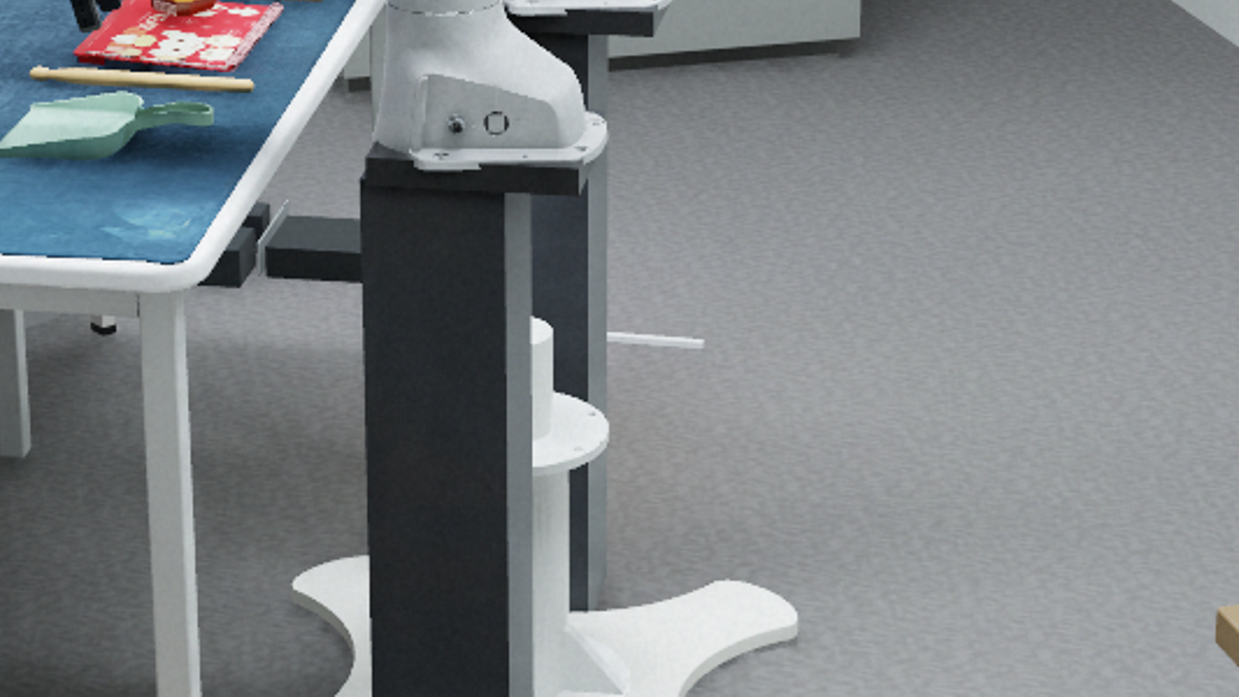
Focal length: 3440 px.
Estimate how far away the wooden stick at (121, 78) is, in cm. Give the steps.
Actual size ~ 23.6 cm
Edges: (30, 73), (253, 87)
Apparent size = sqrt((253 - 30)**2 + (87 - 73)**2) = 223 px
Depth = focal length * actual size / apparent size = 3440 * 23.6 / 223 = 364.1 cm
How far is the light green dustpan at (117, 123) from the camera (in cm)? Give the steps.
Actual size ~ 21.1 cm
Edges: (2, 140), (213, 110)
Apparent size = sqrt((213 - 2)**2 + (140 - 110)**2) = 213 px
Depth = focal length * actual size / apparent size = 3440 * 21.1 / 213 = 340.8 cm
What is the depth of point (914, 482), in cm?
428.5
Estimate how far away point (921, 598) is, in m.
3.986
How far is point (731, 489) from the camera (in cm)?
427.9
